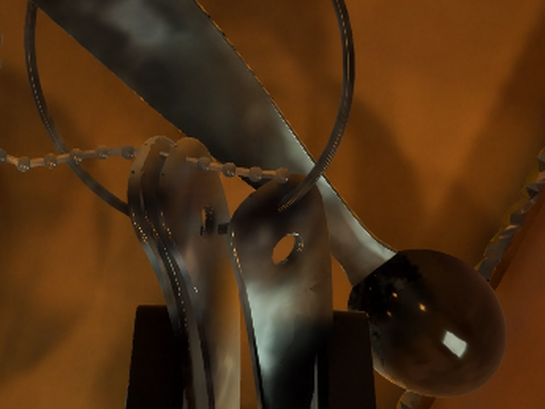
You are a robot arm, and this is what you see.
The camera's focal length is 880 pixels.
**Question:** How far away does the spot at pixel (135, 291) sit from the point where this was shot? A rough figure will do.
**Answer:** 18 centimetres

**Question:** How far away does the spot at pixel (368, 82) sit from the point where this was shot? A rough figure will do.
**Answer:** 17 centimetres

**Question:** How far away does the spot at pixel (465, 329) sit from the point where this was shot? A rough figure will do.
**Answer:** 14 centimetres

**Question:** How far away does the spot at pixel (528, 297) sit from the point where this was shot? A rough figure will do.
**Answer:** 19 centimetres

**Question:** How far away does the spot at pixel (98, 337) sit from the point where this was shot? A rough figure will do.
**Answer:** 19 centimetres

